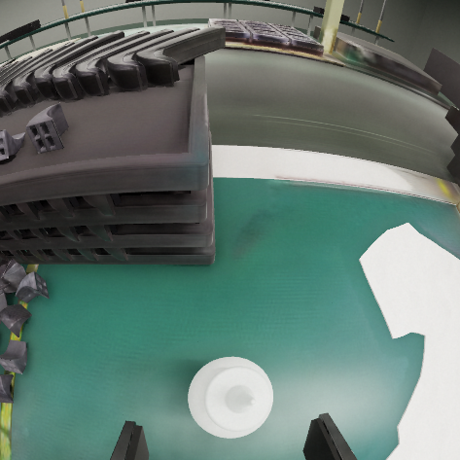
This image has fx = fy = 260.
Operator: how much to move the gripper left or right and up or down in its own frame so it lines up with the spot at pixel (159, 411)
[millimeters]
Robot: Aligning the claw with the spot at pixel (159, 411) in the tool frame takes 39mm to the left and 38mm down.
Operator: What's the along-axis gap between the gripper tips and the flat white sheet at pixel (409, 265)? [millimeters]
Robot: The gripper's remaining advance to be level with the flat white sheet is 115mm.
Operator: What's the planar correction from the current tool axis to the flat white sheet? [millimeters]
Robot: The planar move that aligns the end effector with the flat white sheet is 188mm to the right and 46mm up.
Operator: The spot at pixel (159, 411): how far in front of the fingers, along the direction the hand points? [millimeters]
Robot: The along-axis distance from the fingertips to the spot at pixel (159, 411) works out to 54mm.
